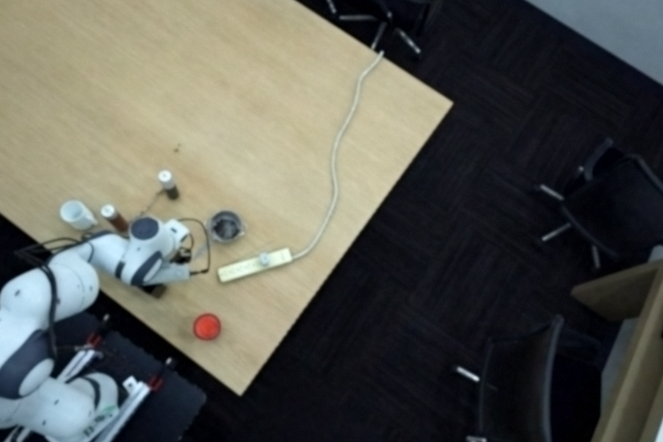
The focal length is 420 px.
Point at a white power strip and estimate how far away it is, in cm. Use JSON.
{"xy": [246, 266], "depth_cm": 153.6}
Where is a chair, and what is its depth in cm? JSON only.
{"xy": [604, 193], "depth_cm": 205.2}
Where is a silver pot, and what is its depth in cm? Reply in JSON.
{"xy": [229, 216], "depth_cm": 160.0}
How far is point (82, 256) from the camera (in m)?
0.983
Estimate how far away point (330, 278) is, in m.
2.349
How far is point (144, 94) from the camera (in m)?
1.734
